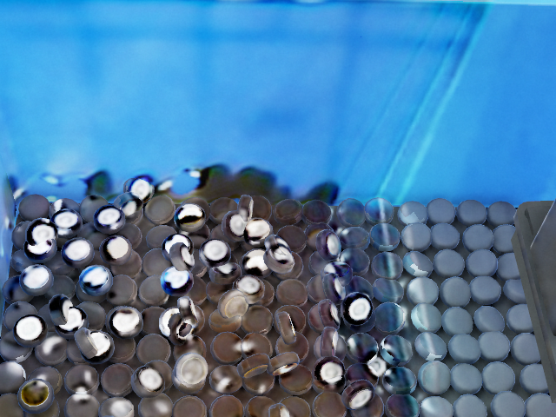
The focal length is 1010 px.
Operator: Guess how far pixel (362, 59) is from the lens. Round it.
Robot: 0.95 m
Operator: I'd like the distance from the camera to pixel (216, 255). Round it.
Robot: 1.05 m
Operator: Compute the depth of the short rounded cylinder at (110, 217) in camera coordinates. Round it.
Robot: 1.06 m
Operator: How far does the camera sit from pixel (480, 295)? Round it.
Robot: 1.06 m
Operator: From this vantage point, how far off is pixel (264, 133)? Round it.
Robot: 1.03 m
